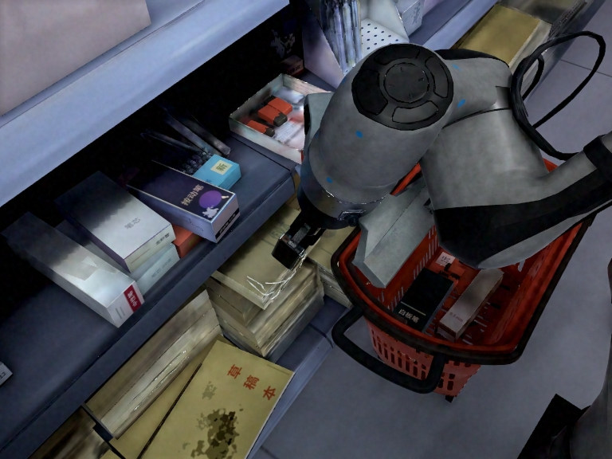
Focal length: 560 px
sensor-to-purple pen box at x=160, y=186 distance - 684 mm
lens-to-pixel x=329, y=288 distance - 1114 mm
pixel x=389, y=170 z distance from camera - 431 mm
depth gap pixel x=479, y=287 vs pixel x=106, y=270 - 548 mm
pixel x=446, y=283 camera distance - 1202 mm
